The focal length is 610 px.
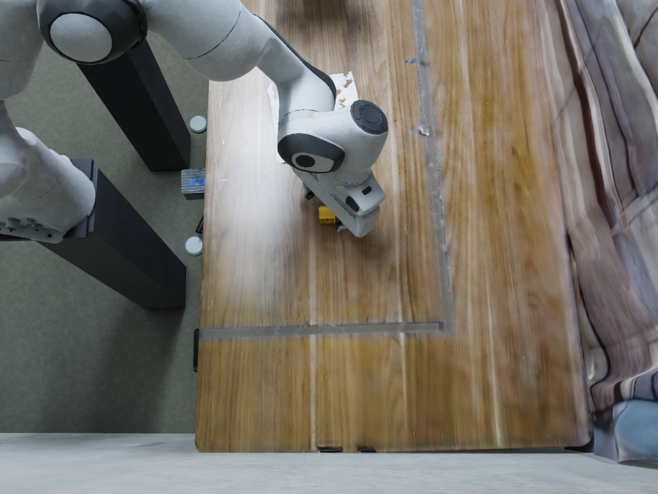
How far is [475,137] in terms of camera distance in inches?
50.98

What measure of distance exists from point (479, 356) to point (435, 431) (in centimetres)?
16.5

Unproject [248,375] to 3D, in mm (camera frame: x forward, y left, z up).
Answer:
(1154, 152, -245)

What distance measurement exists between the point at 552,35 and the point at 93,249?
109.3cm

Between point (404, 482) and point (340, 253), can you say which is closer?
point (404, 482)

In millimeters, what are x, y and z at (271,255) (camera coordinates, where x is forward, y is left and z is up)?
(1218, 115, -17)

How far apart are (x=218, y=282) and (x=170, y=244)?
0.99 metres

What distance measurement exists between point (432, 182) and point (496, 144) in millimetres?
165

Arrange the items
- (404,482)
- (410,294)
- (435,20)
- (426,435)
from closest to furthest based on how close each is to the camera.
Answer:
(404,482) < (426,435) < (410,294) < (435,20)

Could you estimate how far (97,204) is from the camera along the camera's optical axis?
4.122ft

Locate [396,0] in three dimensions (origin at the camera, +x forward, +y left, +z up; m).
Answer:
(1.386, -0.153, 0.563)

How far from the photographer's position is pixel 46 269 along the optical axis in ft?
6.88

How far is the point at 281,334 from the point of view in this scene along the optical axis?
1176 mm

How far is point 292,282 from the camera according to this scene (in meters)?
1.20

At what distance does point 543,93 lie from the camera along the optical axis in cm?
132.6

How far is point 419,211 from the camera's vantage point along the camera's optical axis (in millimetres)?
1248

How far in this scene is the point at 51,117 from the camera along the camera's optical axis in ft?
7.39

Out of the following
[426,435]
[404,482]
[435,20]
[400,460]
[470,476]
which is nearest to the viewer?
[404,482]

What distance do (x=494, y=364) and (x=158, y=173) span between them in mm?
1476

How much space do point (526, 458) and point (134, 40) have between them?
86.6 centimetres

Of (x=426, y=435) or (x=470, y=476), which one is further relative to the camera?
(x=426, y=435)

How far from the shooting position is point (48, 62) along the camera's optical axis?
2316 mm

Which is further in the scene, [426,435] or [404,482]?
[426,435]
